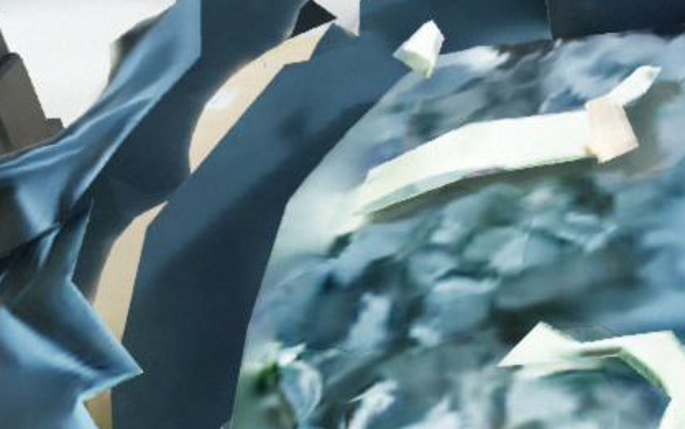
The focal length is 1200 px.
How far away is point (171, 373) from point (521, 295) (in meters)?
0.144

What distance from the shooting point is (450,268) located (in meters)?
0.255

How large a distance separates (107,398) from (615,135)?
0.609 feet

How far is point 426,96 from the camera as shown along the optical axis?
32.4 cm

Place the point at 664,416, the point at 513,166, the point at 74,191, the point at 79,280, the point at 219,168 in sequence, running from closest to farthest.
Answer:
the point at 664,416
the point at 74,191
the point at 513,166
the point at 79,280
the point at 219,168

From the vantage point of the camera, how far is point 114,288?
1.361 feet

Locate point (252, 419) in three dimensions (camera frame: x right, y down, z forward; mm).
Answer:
(-18, 42, 247)

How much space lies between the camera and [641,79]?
0.264 metres

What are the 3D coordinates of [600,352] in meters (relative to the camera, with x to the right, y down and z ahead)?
(0.047, 0.025, 0.219)

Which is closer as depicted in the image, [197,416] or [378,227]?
[378,227]

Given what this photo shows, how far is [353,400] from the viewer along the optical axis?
0.240 meters

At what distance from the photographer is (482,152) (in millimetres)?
267

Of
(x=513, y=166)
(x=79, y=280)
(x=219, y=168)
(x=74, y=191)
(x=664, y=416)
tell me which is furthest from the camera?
(x=219, y=168)

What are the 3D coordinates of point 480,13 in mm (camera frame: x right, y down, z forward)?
(46, -67, 399)

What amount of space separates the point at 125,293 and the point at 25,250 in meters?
0.175

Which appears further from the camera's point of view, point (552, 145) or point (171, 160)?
point (171, 160)

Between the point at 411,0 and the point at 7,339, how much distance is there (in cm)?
23.0

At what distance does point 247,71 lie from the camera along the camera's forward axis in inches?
21.10

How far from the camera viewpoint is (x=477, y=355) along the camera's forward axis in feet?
0.774

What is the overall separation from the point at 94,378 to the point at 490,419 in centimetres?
7.3

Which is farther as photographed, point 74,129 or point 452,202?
point 452,202

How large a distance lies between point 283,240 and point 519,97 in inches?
2.69

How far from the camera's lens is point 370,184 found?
27.9 centimetres
